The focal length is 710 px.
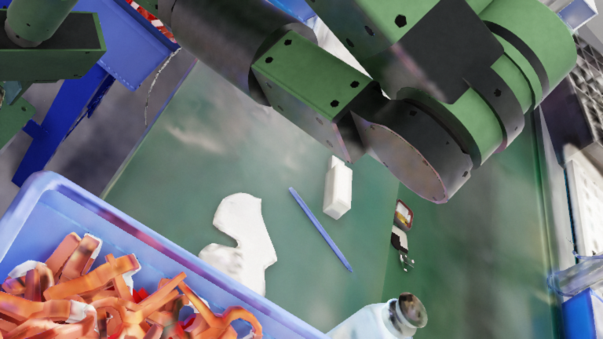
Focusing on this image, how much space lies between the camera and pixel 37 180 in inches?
20.73

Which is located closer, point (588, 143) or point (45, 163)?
point (45, 163)

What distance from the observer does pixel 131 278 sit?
57.0cm

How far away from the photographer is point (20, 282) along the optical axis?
0.525 m

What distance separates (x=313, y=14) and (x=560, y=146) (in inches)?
35.63

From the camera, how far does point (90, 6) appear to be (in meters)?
1.304

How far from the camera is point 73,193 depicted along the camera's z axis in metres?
0.540

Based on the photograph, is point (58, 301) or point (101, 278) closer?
point (58, 301)

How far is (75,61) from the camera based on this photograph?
2.327 ft

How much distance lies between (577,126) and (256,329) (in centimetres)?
143.1

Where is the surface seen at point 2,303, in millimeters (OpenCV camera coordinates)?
(-201, 90, 479)

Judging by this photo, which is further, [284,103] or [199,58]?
[199,58]

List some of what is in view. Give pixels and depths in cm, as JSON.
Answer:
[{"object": "white block", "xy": [335, 198], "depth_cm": 96.6}]

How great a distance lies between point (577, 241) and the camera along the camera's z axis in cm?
152.6

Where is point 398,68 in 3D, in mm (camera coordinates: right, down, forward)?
(52, -54, 384)

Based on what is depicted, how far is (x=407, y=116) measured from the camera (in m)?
0.376

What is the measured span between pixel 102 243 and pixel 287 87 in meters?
0.237

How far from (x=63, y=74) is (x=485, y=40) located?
0.491 m
